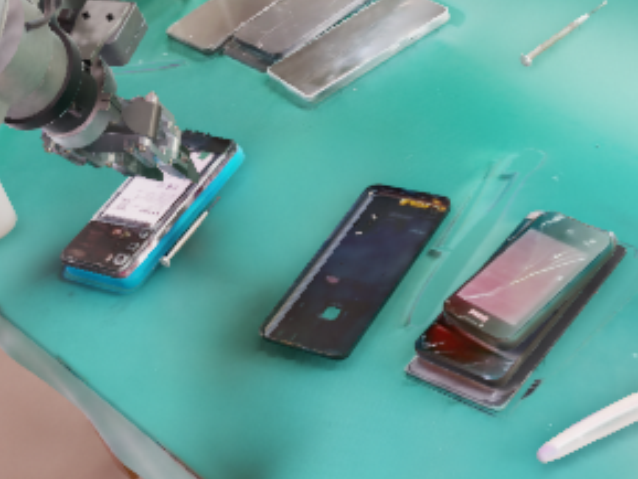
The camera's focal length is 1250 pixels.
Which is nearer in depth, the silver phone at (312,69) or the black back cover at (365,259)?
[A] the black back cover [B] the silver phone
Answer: A
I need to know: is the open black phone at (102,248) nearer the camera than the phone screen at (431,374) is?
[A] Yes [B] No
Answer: B
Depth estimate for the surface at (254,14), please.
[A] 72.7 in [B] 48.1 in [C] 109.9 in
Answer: B
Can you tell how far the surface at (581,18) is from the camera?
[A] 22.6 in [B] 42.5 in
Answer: B
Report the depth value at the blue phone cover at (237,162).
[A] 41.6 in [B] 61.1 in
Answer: A
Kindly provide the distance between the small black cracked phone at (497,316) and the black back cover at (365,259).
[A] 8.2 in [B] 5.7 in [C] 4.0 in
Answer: B
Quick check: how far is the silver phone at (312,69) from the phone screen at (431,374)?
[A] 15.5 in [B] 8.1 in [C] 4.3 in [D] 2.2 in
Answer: A
